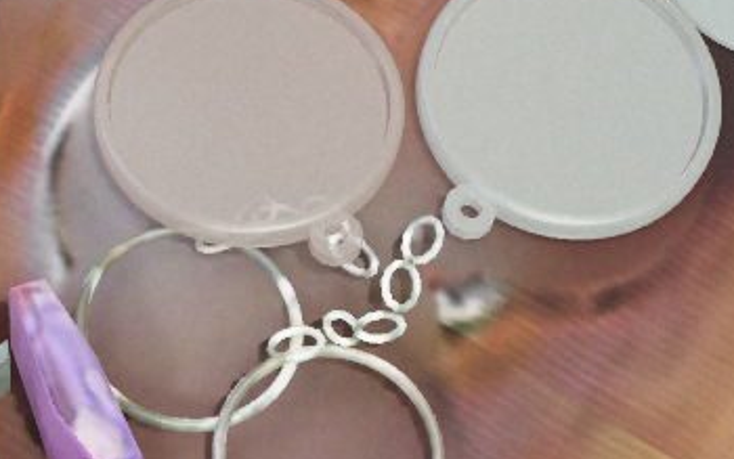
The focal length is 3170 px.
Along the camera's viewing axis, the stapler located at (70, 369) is 39.0 centimeters out.
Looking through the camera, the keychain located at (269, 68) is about 42.8 centimeters away.
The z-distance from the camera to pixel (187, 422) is 40.7 centimeters.
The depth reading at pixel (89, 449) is 38.6 centimeters.
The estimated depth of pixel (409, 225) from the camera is 42.1 centimeters.
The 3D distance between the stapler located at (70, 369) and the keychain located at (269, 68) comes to 5.9 centimeters.
